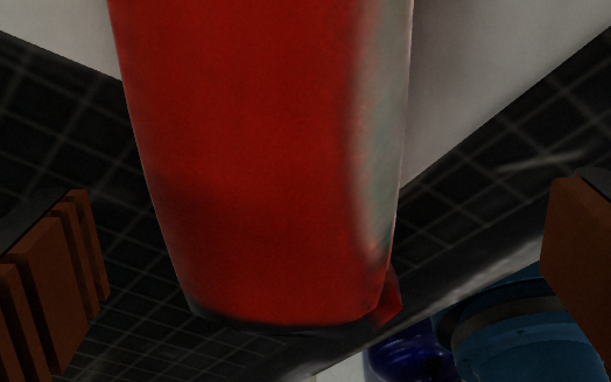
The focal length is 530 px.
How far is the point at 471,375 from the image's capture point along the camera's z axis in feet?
1.597

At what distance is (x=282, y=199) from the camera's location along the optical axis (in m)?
0.076

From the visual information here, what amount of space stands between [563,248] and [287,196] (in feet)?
0.120

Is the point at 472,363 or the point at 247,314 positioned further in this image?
the point at 472,363

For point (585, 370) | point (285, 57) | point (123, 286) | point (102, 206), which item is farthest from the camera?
point (585, 370)

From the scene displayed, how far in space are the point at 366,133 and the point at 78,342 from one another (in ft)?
0.146

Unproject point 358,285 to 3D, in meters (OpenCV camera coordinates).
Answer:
(0.010, 0.017, 0.097)

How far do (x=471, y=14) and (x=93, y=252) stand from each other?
2.42 inches

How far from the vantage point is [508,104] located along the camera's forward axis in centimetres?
8.8

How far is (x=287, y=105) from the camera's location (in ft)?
0.210

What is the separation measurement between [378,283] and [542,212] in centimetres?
3.8

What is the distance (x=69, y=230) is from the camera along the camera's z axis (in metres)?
0.064

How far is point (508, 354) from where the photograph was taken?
43.0 centimetres

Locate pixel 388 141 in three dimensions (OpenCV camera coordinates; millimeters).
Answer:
(12, -7, 74)

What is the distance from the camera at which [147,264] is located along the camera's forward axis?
120 mm

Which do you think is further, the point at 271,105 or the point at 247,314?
the point at 247,314

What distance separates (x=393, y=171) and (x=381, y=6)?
2.8 cm

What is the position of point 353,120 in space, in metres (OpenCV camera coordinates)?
(0.006, -0.009, 0.068)

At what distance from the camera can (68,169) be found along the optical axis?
3.82 inches

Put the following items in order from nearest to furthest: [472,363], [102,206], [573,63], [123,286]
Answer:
[573,63] → [102,206] → [123,286] → [472,363]

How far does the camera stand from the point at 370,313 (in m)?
0.113

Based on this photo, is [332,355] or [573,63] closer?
[573,63]
